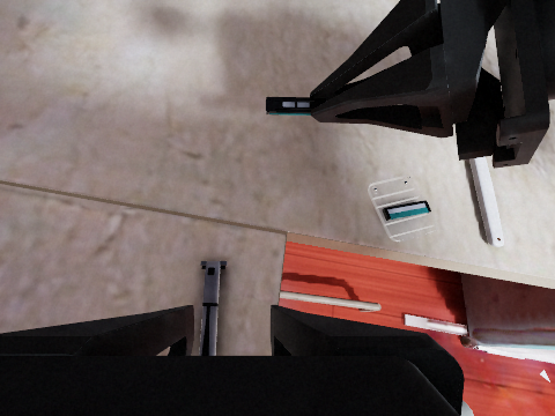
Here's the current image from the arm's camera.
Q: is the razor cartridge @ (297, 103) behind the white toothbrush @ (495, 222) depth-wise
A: no
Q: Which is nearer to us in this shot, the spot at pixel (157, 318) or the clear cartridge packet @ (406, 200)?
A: The spot at pixel (157, 318) is closest.
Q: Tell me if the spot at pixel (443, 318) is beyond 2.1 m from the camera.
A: no
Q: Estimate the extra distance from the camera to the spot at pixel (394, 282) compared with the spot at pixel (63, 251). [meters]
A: Just about 0.683 m.
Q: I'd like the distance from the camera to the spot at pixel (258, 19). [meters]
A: It's about 0.338 m away.
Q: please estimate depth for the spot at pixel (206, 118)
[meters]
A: Looks like 0.273 m.
